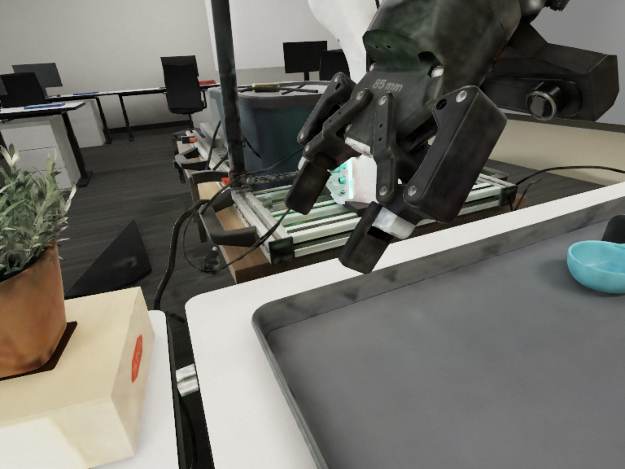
[request] How far away from the viewer does the potted plant seen at column 38, row 334 sit (centimetres)? Leave out the unit.
[reply] 24.4
[request] If I'm looking through this camera, how far away is the spot at column 604, row 92 (centimetres)? Leave out the unit.
[reply] 21.4
[request] Tell me how far into the scene the spot at column 622, row 387 sits, measured from the camera. [centimetres] Leave out the unit.
[reply] 26.9
[request] From this vantage point, how far off is the spot at column 544, row 335 (centimetres)? Leave out the unit.
[reply] 32.4
[request] How much larger is the depth of the spot at column 495, row 236 than that of the spot at column 331, row 124 (centimetres)? Leave out the unit.
[reply] 21.0
[request] Give me the range from the camera to the spot at column 525, row 111. [centimetres] Leave out the unit.
[reply] 25.9
[request] Say whether the spot at column 360, row 391 is located less than 10 centimeters from the camera that shot this. (Y/N)
[reply] N
[request] Please determine how far apart the spot at column 360, row 391 and the potted plant seen at column 38, row 334 are. [centimetres] Leave out the unit.
[reply] 22.8
